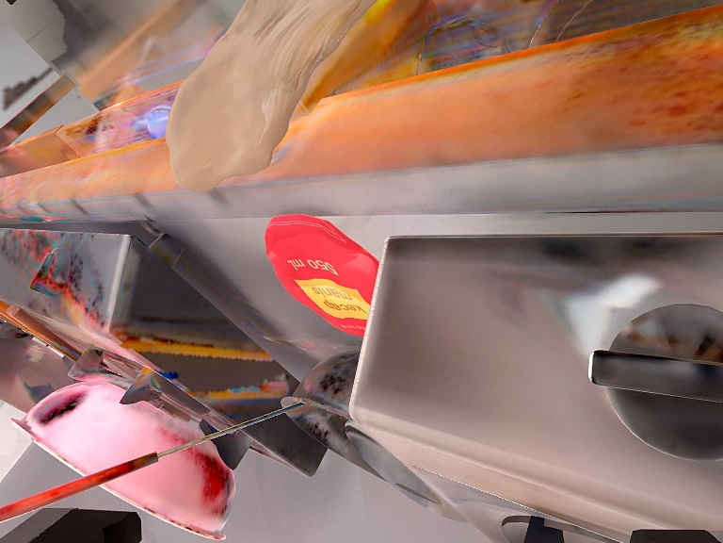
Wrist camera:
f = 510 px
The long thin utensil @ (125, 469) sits 40.2 centimeters from the camera.
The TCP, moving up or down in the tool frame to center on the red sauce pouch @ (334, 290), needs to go 2.3 centimeters up.
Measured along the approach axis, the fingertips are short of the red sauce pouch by 29.3 centimeters.
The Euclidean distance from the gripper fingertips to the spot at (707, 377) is 11.4 centimeters.
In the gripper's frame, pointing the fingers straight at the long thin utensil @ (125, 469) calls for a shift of 20.4 centimeters left and 11.9 centimeters down.
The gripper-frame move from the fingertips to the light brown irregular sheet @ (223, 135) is 11.4 centimeters left, 13.3 centimeters up and 27.4 centimeters forward.
